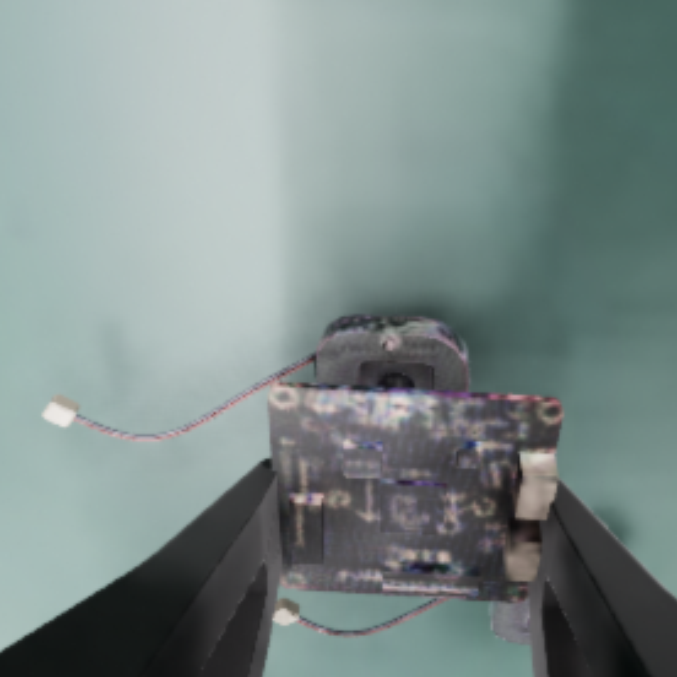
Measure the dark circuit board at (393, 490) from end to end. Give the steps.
Actual size: about 3.7 cm
Endpoints: (277, 484), (551, 500)
Size in the image = sqrt((551 - 277)^2 + (500 - 484)^2) = 274 px
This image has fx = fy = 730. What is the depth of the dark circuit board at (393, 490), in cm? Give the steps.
Distance = focal length * actual size / size in the image = 730 * 3.7 / 274 = 9.9 cm
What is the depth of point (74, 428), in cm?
14.7
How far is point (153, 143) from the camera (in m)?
0.117
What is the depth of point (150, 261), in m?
0.128
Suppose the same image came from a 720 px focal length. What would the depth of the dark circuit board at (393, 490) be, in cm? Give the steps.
Distance = focal length * actual size / size in the image = 720 * 3.7 / 274 = 9.7 cm
